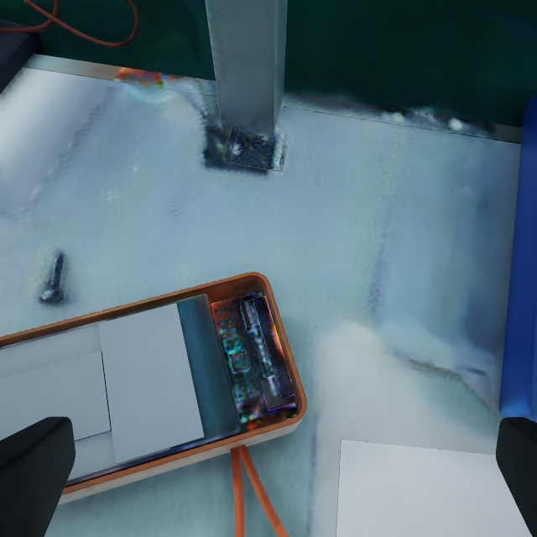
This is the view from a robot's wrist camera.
Straight-line range from the fingertips to the small screw: 18.4 centimeters.
In the tool frame, the grey metal post at pixel [253, 62] is offset from the fingertips by 1.2 centimeters left, 11.0 centimeters up and 17.9 centimeters forward.
In the eye-in-hand camera, the up/down gap between the gripper's aim and the spot at [193, 37] is 15.3 centimeters up.
Lining up the fingers on the spot at [249, 66] means moving them 1.4 centimeters left and 10.8 centimeters up.
In the plane perpendicular to the gripper's axis, the tool must move to align with the spot at [455, 129] by 12.4 centimeters right and 7.9 centimeters up.
The gripper's remaining advance to be level with the spot at [249, 66] is 18.2 centimeters.
The horizontal offset in the image from the tool tip to the orange power bank case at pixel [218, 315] is 2.7 centimeters left.
